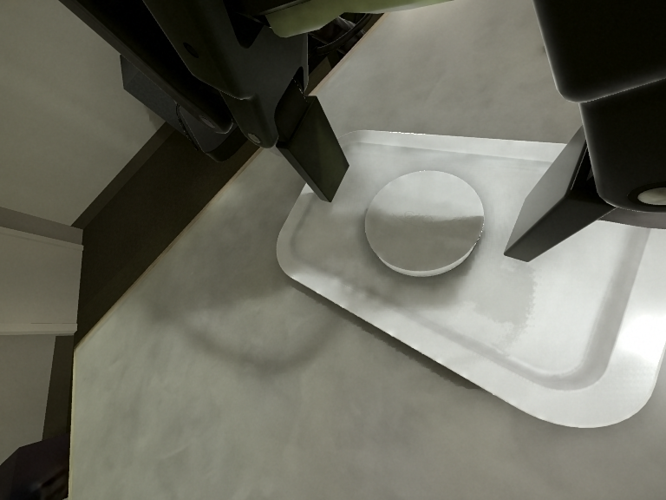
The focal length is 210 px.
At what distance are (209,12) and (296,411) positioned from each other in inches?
6.61

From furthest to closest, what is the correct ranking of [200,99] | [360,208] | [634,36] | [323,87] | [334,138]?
1. [323,87]
2. [360,208]
3. [334,138]
4. [200,99]
5. [634,36]

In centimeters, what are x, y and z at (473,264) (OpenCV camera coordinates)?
(6.0, 0.6, 9.0)

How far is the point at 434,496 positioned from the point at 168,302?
251mm

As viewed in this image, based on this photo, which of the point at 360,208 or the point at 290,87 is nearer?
the point at 290,87

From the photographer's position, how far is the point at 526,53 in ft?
0.466

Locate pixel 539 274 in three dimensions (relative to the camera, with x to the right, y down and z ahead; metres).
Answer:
(0.079, 0.009, 0.080)

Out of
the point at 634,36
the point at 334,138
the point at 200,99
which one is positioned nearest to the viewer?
the point at 634,36

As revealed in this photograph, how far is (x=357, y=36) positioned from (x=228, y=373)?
1.408 ft

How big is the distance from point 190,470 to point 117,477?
0.085m

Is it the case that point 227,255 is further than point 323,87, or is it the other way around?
point 323,87

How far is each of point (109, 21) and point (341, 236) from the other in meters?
0.102

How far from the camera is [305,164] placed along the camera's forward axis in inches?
3.11

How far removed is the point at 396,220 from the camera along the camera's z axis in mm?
99

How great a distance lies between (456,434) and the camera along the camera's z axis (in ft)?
0.323

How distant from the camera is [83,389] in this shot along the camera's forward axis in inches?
8.95

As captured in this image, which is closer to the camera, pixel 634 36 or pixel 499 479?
pixel 634 36

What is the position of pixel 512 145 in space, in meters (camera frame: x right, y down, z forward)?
(0.082, -0.048, 0.097)

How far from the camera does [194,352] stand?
0.179 m

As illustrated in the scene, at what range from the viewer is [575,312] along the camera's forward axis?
73 mm

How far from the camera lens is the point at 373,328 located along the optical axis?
12.8 cm

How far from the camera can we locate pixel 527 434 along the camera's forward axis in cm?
9.0

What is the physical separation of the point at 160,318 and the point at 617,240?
12.40 inches
